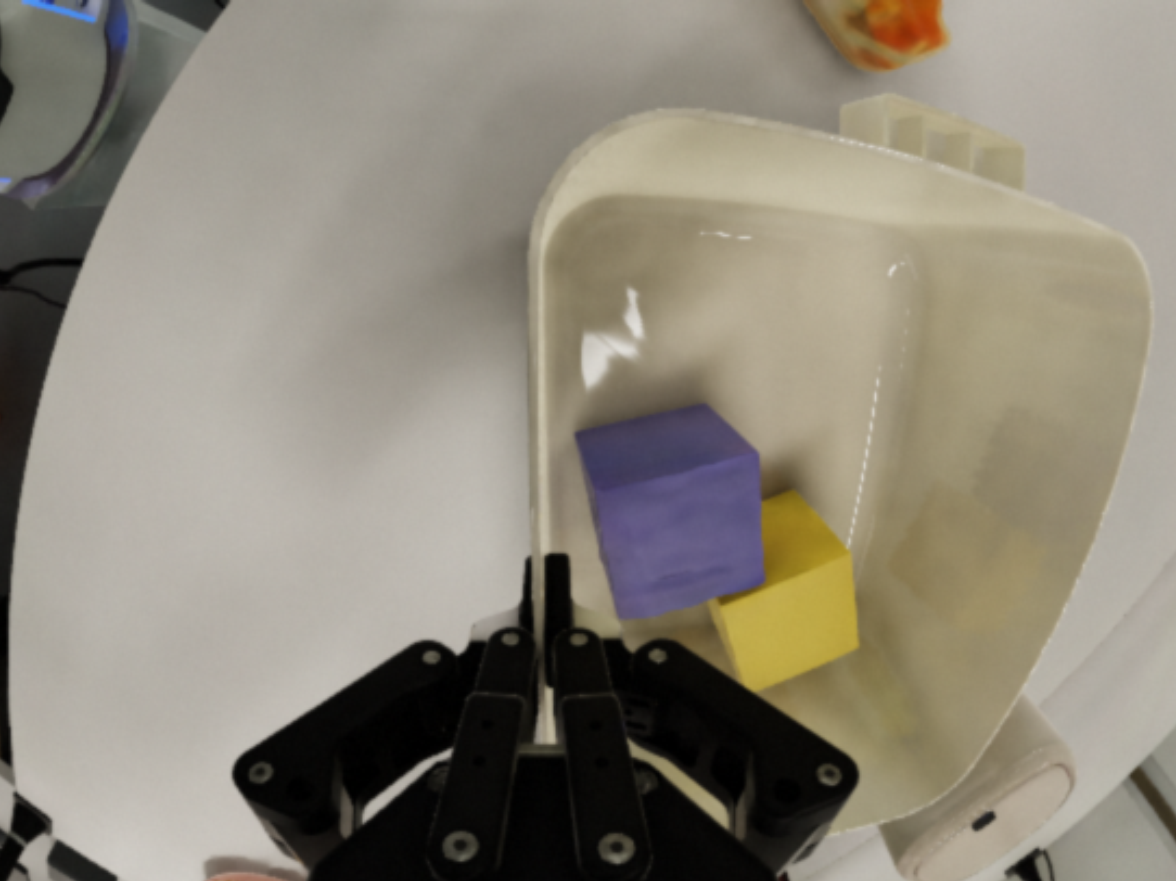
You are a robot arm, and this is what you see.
What's the camera's distance to the yellow block? In inches, please. Tell me briefly. Answer: It's about 9.3 inches away.
would the purple cube be more than 5 inches across Answer: Nope.
Report the depth value at the purple cube. In inches, please. Tell me briefly. Answer: Around 7.7 inches.
